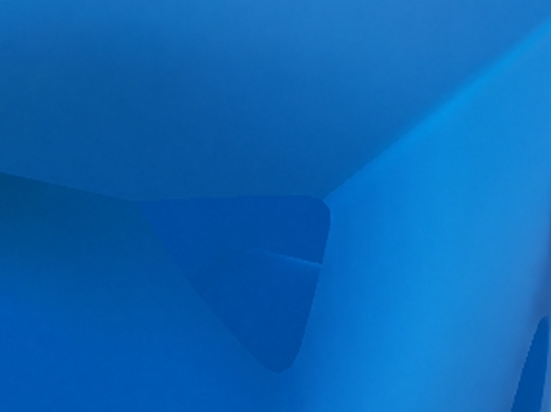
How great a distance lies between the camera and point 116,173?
0.02 metres

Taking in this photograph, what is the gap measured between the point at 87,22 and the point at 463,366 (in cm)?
2.8

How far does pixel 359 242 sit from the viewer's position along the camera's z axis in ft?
0.07

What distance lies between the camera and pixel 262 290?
79mm

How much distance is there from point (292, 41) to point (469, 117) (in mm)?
12

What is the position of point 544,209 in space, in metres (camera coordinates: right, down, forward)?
(0.022, 0.000, 0.058)

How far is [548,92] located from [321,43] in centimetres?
2.0

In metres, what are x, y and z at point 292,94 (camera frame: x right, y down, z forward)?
(0.001, -0.004, 0.027)

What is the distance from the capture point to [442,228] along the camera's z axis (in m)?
0.03

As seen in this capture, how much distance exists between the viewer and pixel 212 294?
3.14 inches

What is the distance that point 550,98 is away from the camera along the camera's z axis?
5.0cm

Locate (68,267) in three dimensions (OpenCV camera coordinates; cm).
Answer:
(-0.5, 0.2, 2.0)

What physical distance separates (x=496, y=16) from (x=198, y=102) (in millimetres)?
28

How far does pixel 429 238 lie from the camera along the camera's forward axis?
0.03m

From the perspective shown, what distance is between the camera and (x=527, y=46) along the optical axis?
3.8cm

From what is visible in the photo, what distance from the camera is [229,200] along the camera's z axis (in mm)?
85

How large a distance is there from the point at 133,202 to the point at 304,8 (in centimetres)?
3.4

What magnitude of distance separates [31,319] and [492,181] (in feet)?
0.08
